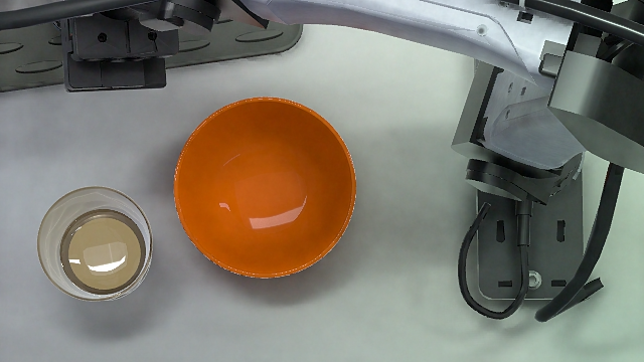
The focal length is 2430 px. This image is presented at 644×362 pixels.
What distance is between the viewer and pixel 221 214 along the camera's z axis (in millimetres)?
1617

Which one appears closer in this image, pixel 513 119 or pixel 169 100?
pixel 513 119

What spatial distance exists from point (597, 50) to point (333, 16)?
0.14 m

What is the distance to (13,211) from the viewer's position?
1626 millimetres

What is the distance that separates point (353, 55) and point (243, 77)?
76mm

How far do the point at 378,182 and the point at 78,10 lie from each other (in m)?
0.43

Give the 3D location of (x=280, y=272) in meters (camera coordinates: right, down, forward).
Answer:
(-0.027, 0.059, 1.567)

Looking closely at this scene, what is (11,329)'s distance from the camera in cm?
161.6

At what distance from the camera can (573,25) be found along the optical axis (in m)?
1.19

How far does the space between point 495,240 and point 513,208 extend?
25mm

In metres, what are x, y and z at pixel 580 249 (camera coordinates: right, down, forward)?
(0.171, 0.046, 1.607)

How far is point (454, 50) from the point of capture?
124.4 centimetres

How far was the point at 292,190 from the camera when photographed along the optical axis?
5.321 ft

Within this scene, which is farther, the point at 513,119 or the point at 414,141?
the point at 414,141

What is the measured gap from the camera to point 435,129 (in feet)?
5.36

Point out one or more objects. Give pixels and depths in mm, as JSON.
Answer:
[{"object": "amber drinking glass", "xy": [81, 242], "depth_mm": 1615}, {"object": "orange bowl", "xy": [228, 197], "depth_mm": 1621}]

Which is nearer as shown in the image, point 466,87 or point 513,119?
point 513,119

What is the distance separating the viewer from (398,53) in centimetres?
164.0
